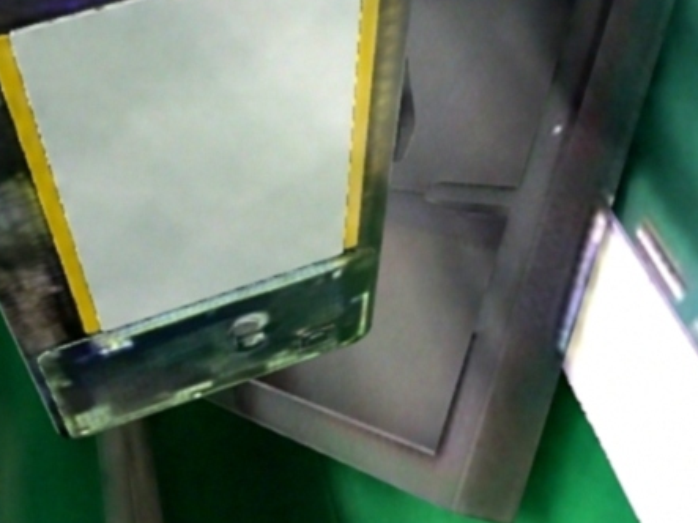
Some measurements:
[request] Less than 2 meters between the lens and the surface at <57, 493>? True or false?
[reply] true
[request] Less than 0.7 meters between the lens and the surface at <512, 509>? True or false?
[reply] true
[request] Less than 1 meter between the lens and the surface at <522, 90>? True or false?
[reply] true
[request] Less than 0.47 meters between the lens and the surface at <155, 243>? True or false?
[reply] true
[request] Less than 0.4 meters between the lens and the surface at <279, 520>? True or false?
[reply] false
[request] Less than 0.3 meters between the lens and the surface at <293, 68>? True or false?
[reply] true
